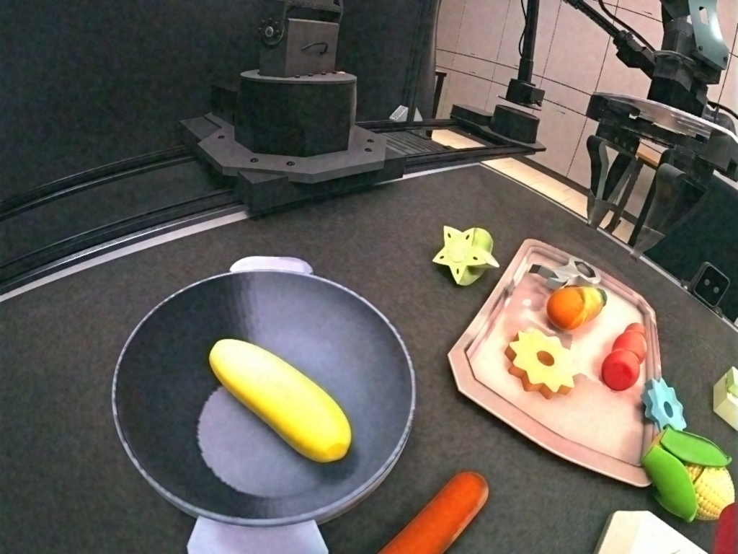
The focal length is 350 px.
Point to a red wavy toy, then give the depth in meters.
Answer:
(618, 372), 0.191 meters

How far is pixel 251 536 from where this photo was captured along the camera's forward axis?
0.08 meters

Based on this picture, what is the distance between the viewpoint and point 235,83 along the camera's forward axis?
422 millimetres

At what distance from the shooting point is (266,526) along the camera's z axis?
0.270 feet

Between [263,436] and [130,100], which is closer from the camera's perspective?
[263,436]

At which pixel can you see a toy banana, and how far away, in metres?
[277, 389], 0.143 metres

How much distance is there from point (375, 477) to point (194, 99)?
540 mm

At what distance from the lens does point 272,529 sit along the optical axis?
83mm

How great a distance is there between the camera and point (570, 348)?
227 mm

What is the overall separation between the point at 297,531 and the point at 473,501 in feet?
0.26

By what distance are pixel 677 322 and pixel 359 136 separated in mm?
423

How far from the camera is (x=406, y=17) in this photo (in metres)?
0.51

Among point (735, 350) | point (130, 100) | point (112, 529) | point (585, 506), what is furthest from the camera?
point (130, 100)

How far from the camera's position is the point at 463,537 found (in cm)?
12.6

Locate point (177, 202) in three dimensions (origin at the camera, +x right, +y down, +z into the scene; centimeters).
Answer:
(-17.2, -6.7, 28.2)

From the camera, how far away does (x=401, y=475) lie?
0.490ft

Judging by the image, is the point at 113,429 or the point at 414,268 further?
the point at 414,268

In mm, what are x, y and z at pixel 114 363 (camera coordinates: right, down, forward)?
(-149, 51, 167)

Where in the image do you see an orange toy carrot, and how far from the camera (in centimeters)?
(578, 309), 22.1 centimeters

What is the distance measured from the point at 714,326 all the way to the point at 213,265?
54.9 centimetres

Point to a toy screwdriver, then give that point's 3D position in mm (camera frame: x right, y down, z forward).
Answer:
(460, 502), at (38, 93, 123)
